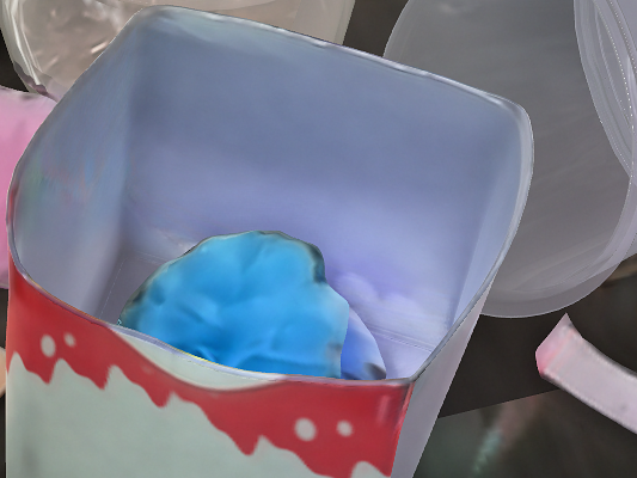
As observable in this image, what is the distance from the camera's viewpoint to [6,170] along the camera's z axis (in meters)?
0.60

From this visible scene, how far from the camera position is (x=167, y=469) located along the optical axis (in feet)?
1.72

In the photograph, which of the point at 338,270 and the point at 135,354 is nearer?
the point at 135,354

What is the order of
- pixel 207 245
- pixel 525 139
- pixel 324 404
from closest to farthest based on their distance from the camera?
pixel 324 404 → pixel 525 139 → pixel 207 245

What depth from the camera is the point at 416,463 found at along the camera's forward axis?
54.1 cm

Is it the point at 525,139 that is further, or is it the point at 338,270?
the point at 338,270

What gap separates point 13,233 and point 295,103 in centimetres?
7.8

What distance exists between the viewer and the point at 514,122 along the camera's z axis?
53.7cm

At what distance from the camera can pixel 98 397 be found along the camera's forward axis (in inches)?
20.27

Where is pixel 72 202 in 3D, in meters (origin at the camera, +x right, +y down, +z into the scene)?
(-0.050, -0.007, 0.552)

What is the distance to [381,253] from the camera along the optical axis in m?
0.58

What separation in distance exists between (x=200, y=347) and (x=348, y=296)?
4.7 centimetres

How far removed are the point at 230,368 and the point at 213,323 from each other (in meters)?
0.07

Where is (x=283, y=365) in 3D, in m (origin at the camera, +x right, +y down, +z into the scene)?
(-0.007, 0.026, 0.554)

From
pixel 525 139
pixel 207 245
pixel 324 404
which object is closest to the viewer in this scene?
pixel 324 404

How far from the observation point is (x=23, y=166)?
1.699 ft

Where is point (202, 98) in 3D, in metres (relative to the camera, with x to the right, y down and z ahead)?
(-0.024, -0.029, 0.567)

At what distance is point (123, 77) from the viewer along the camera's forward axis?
0.56 meters

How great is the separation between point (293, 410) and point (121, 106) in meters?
0.10

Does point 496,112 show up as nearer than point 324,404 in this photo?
No

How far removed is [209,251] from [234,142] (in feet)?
0.08

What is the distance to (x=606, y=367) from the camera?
23.72 inches
